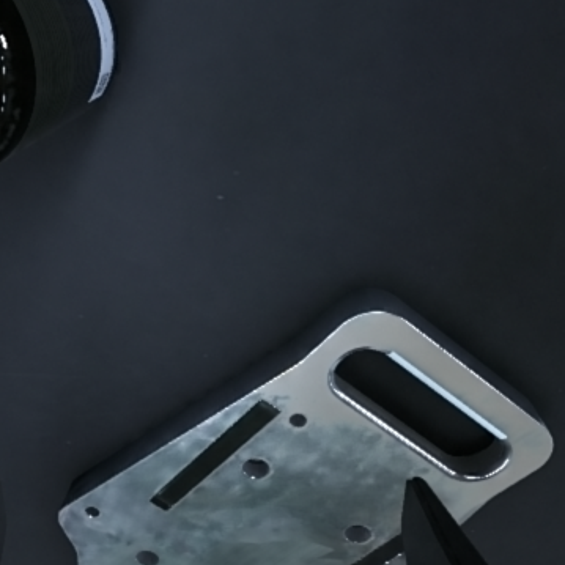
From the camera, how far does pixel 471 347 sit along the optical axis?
262 millimetres

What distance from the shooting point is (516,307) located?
0.824 ft

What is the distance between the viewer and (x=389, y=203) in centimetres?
22.5

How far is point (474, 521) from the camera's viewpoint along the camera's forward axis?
32.1cm

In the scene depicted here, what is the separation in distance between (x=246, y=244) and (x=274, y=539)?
171 millimetres

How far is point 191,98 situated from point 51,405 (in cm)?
18.6

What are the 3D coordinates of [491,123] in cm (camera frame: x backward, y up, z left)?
(-21.0, 6.3, -7.9)

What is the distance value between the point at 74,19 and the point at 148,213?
9.3 centimetres

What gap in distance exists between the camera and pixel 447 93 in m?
0.203

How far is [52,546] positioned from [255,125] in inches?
11.98

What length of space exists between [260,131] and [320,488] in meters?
0.183

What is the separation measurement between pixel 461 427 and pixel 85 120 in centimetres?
23.6

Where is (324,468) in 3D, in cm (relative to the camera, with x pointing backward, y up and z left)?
(-27.3, -9.0, -1.9)

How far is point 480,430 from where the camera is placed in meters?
0.287

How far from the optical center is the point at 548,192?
0.224 m

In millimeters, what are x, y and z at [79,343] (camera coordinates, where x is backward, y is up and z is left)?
(-260, -30, 106)

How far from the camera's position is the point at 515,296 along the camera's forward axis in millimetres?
248

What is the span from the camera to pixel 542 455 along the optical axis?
268 mm
